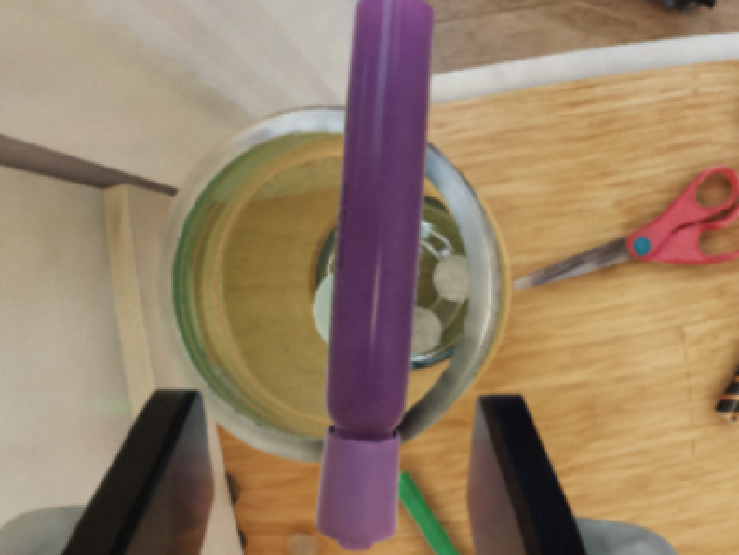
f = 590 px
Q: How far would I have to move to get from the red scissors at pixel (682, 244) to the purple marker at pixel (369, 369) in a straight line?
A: 21.8 cm
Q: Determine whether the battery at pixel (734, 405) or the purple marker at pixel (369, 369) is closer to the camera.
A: the purple marker
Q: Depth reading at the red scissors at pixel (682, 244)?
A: 26.7 cm
